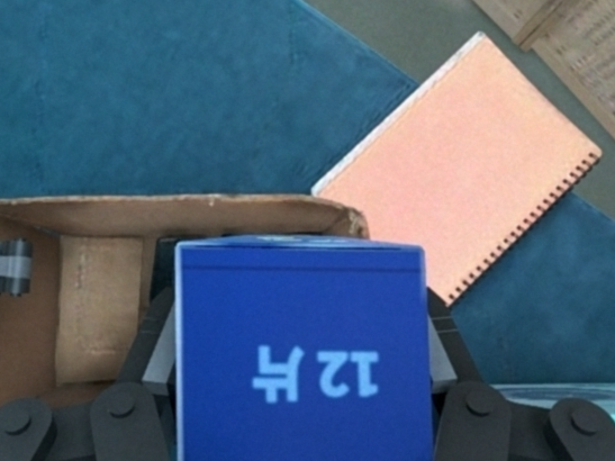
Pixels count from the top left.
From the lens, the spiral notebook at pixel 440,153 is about 503 millimetres away.
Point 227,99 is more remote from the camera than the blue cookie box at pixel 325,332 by 399 millimetres.
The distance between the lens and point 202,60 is 506 millimetres.
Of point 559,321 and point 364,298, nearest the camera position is point 364,298.
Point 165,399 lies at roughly 116 millimetres from the camera.
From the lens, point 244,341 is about 104 millimetres away.
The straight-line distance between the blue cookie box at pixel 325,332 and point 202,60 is 444 millimetres.
